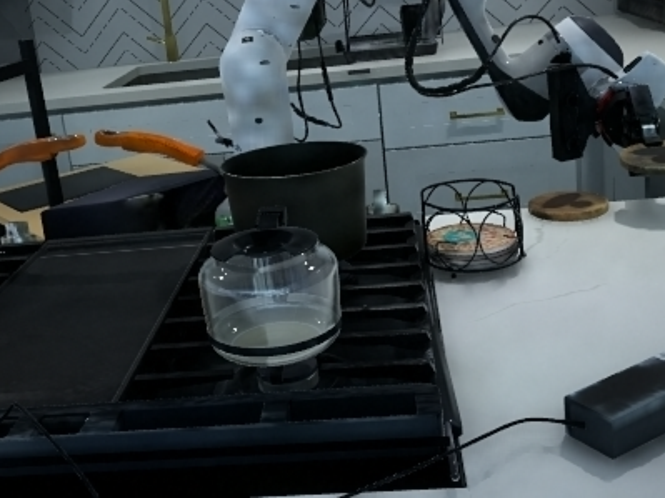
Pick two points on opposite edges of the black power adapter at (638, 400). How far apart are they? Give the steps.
True size ≈ 5.6 cm
Endpoints: (623, 370), (657, 437)
Size in pixels = sqrt((657 - 623)^2 + (437 - 370)^2) = 75 px
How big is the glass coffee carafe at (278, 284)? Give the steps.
True size ≈ 11.8 cm
Endpoints: (201, 298), (337, 275)
Size in pixels = sqrt((337 - 201)^2 + (298 - 275)^2) = 138 px
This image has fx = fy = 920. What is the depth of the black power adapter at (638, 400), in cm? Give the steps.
Depth = focal length * true size / size in pixels = 920 * 5.6 / 75 = 68.7 cm
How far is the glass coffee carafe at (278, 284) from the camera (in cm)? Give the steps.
Depth = focal length * true size / size in pixels = 920 * 11.8 / 138 = 78.7 cm
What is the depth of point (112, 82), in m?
2.859
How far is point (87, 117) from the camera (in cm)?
267.5
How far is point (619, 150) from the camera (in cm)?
228.4
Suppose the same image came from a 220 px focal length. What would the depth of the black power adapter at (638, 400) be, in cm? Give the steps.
Depth = focal length * true size / size in pixels = 220 * 5.6 / 75 = 16.4 cm
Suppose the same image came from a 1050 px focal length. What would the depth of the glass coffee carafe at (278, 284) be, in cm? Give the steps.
Depth = focal length * true size / size in pixels = 1050 * 11.8 / 138 = 89.8 cm
